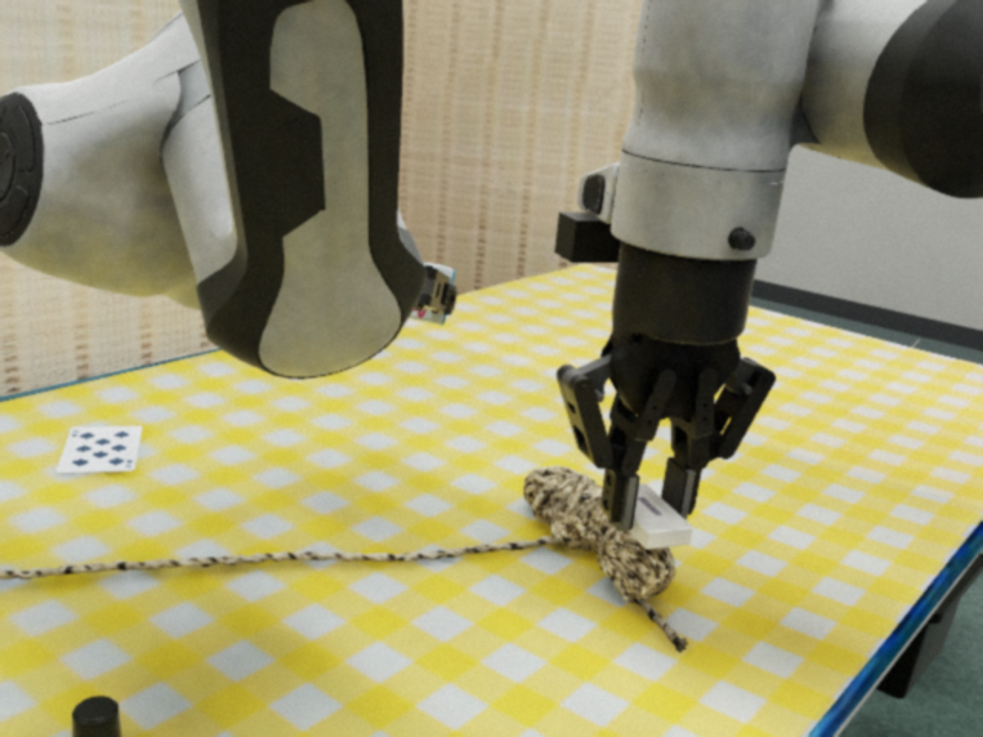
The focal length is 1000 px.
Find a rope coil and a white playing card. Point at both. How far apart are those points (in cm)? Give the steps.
Rope coil: pixel (556, 484), depth: about 73.1 cm
White playing card: pixel (100, 452), depth: about 79.2 cm
Offset across the image: about 35.7 cm
Depth offset = 79.2 - 73.1 = 6.1 cm
Distance = sqrt(offset across the image^2 + depth offset^2) = sqrt(35.7^2 + 6.1^2) = 36.2 cm
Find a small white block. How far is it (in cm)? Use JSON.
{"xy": [655, 528], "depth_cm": 58.1}
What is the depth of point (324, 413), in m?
0.91
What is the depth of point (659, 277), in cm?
52.8
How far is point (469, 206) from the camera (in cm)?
156.4
